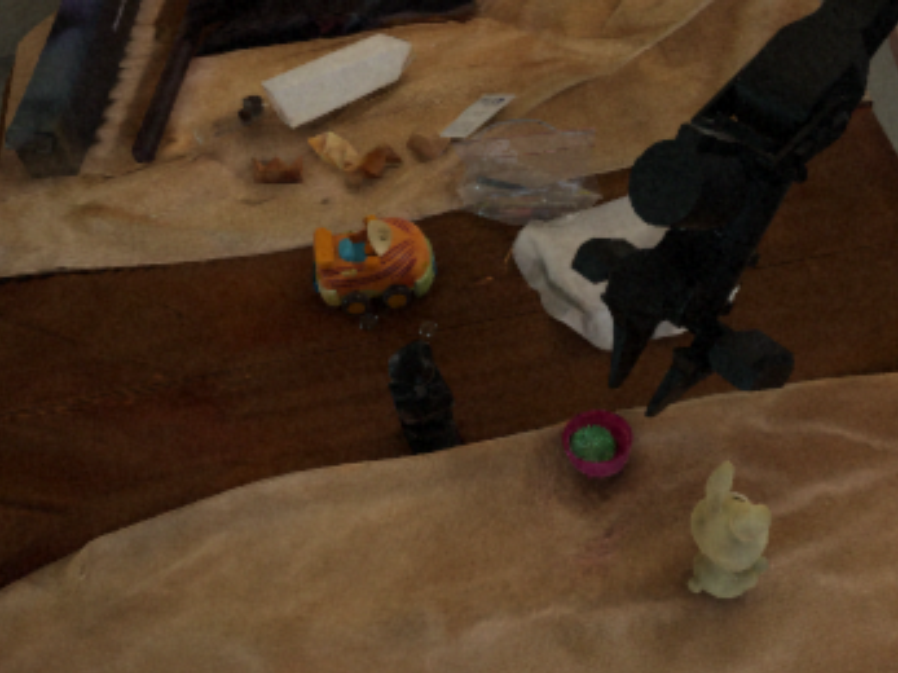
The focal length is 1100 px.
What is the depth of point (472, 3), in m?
1.360
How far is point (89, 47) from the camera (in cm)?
136.1
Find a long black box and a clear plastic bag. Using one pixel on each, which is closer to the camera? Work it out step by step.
Long black box: at (81, 68), depth ≈ 134.0 cm
Clear plastic bag: at (536, 172), depth ≈ 112.0 cm
Comparison: 112.0 < 134.0
Closer: clear plastic bag
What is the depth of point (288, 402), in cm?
107.7
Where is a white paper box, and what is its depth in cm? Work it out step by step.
Location: (361, 58)
Edges: (274, 106), (411, 47)
Span in the image = √((411 − 274)² + (106 − 47)²) = 149 px
True span ≈ 17.2 cm
Depth = focal length × true span ÷ span in the image = 1100 × 17.2 ÷ 149 = 127.0 cm
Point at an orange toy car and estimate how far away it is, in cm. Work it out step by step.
Location: (371, 249)
Edges: (313, 275), (431, 252)
Span in the image = √((431 − 313)² + (275 − 252)²) = 120 px
True span ≈ 12.1 cm
Depth = focal length × true span ÷ span in the image = 1100 × 12.1 ÷ 120 = 110.9 cm
